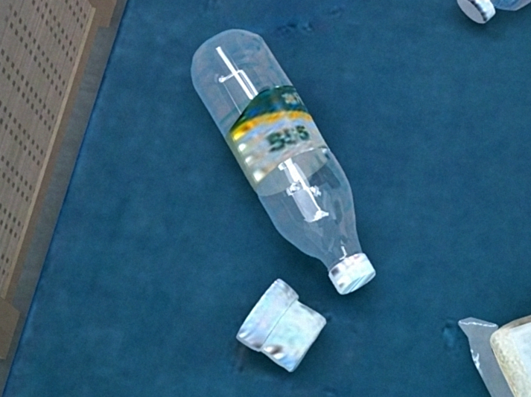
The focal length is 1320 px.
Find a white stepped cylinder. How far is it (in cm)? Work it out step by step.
Pixel: (284, 337)
Endpoints: (275, 362), (311, 308)
Span in the image = sqrt((311 - 275)**2 + (362 - 308)**2) = 65 px
Real span ~ 4.8 cm
Depth = focal length * real span / span in the image = 1320 * 4.8 / 65 = 97.5 cm
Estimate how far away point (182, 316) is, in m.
1.03
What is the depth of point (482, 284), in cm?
101.0
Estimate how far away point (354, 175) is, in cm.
105.4
